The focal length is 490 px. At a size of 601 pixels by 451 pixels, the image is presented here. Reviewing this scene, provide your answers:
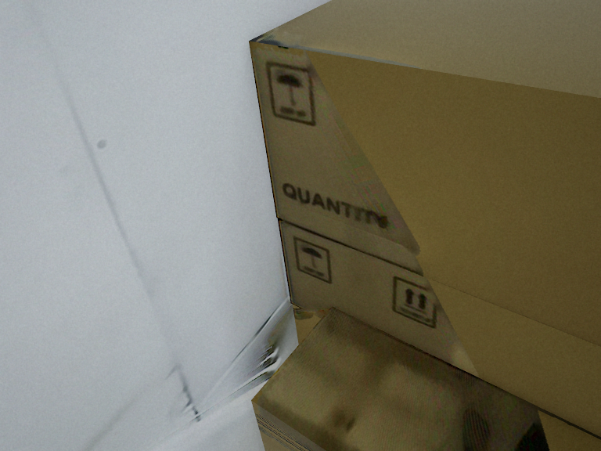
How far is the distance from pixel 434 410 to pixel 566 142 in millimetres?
410

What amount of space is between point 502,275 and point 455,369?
8.32 inches

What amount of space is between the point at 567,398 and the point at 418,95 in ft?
1.437

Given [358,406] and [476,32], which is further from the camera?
[358,406]

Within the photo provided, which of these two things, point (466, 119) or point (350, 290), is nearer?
point (466, 119)

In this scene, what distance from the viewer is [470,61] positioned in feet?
1.662

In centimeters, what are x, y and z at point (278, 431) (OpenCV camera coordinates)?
(-3.3, 30.4, 72.3)

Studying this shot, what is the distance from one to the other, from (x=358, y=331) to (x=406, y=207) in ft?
0.883

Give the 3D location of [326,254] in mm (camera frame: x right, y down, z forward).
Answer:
(42, 45, 774)

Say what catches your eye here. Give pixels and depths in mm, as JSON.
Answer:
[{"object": "carton", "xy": [459, 337], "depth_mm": 695}]

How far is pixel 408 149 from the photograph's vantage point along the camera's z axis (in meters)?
0.569

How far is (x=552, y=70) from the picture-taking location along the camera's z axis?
18.51 inches

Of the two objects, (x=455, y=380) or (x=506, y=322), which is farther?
(x=455, y=380)

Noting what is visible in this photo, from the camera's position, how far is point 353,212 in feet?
2.250

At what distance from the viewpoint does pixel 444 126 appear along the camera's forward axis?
0.524m

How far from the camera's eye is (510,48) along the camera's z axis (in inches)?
20.58

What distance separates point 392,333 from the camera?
786 mm

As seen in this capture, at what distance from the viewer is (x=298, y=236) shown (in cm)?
79.3
